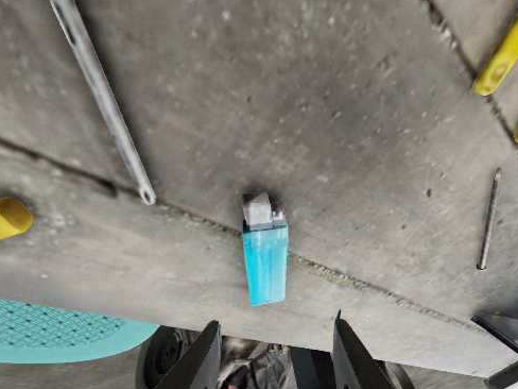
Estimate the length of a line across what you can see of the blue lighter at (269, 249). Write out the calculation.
True size ~ 2.3 cm
Opposite edges: (244, 249), (287, 249)
Size in the image = 287 - 244 = 43 px
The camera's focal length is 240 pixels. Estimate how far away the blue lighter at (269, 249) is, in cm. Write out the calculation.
Distance = focal length * true size / size in the image = 240 * 2.3 / 43 = 12.8 cm
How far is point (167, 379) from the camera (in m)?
0.063
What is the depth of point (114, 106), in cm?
8.7
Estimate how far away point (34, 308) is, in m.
0.322
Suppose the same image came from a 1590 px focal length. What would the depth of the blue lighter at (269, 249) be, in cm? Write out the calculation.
Distance = focal length * true size / size in the image = 1590 * 2.3 / 43 = 85.0 cm
